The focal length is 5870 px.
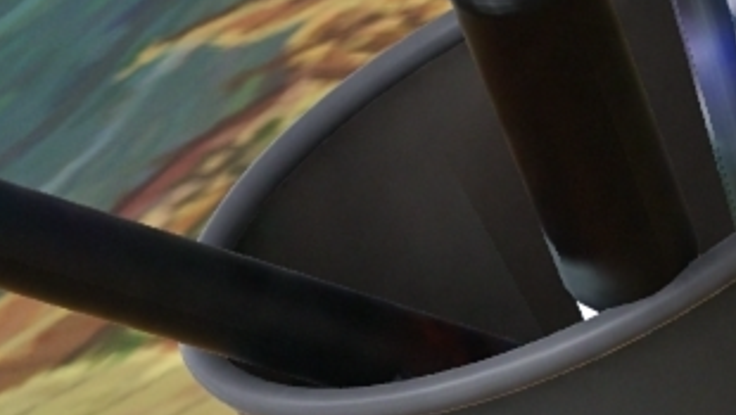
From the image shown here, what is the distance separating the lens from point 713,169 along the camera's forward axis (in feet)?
2.063

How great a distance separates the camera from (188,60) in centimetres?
85.5

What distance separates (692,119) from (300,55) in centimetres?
21.6

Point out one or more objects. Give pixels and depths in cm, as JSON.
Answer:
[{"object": "marker", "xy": [606, 119], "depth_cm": 52.6}]

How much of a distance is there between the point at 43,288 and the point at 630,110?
60 millimetres

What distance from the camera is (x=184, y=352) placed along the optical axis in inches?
22.96

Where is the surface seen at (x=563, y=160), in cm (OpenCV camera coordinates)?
(1.8, -0.4, 52.9)

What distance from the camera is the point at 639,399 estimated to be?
552 mm

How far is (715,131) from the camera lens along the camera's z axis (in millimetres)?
605

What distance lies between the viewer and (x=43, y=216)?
1.796 ft

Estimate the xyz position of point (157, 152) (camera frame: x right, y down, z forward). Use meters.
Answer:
(-0.030, -0.008, 0.832)

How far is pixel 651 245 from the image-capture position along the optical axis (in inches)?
21.31

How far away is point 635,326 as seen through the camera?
0.546 meters
